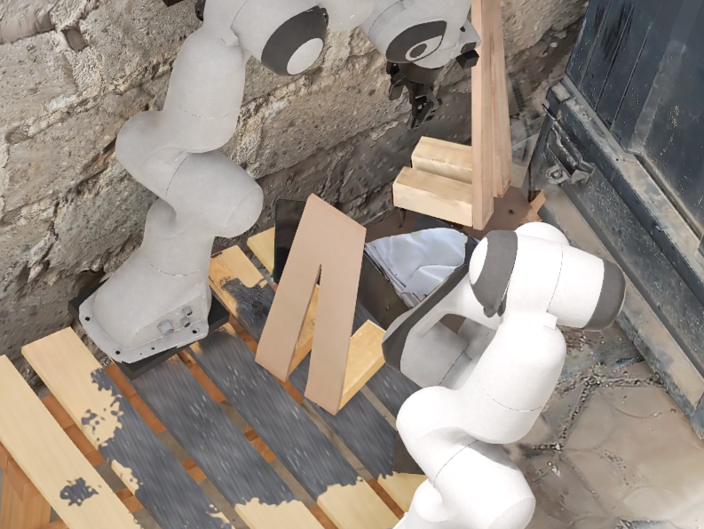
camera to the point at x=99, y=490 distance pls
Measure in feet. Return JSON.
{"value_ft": 13.2}

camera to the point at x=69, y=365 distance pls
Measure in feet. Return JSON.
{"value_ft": 13.6}

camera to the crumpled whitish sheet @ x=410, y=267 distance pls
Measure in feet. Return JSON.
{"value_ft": 15.0}

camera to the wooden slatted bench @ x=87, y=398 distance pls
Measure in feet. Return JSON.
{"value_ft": 13.5}

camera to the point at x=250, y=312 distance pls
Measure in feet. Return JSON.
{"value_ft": 14.0}

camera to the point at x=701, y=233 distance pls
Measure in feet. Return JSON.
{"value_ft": 14.9}

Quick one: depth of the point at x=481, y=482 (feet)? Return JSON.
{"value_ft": 11.9}

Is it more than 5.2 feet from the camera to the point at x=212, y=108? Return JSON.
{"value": true}

